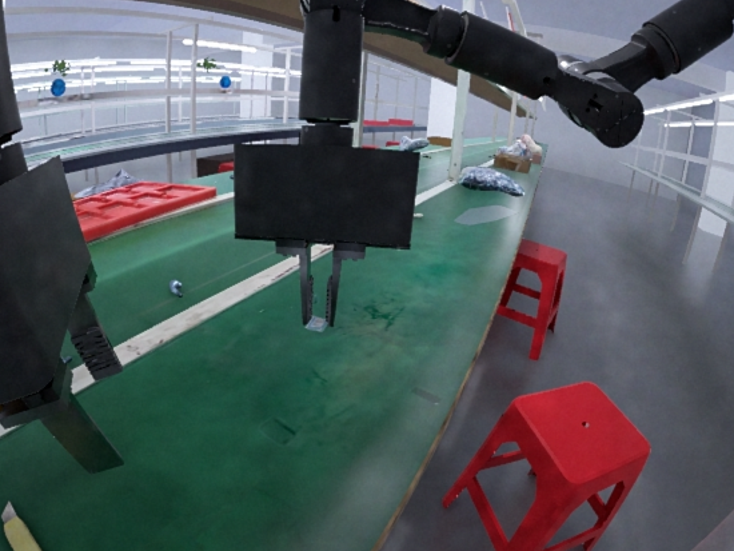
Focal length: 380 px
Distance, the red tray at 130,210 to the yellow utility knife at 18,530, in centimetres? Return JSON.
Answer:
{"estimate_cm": 80.7}
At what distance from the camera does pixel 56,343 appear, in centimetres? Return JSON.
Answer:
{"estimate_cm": 12.1}
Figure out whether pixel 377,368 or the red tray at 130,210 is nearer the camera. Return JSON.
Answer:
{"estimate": "pixel 377,368"}
